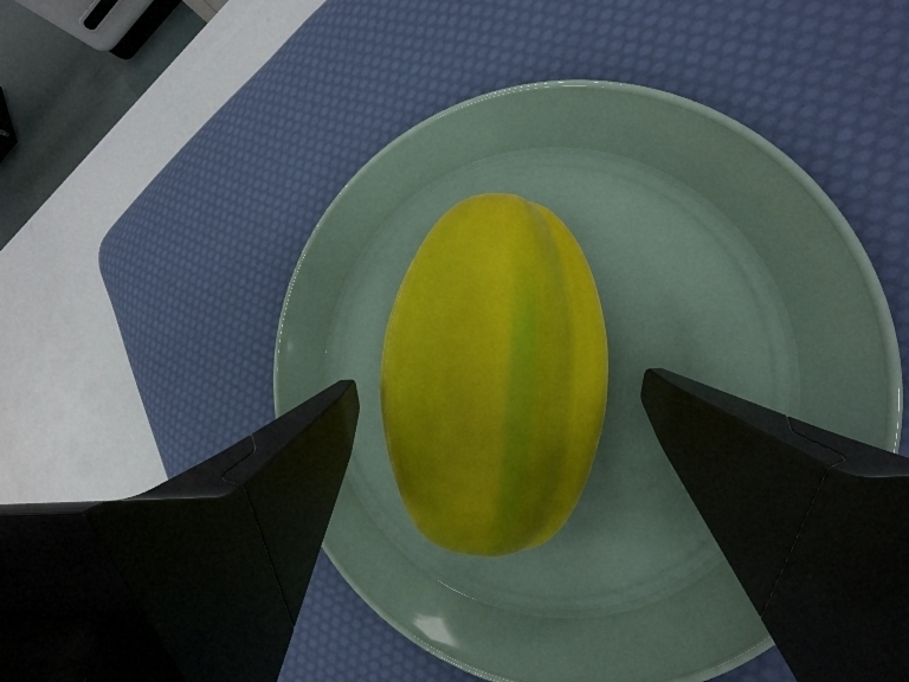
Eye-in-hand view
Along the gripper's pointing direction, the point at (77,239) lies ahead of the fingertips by 24.5cm.
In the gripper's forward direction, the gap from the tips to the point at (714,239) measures 3.2cm.
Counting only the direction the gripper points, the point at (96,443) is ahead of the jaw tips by 15.5cm.
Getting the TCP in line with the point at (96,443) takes 29.9cm to the left and 14.6cm down.
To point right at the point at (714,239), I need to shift 7.1cm to the right and 3.7cm up.
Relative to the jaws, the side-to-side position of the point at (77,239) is 33.5cm to the left.
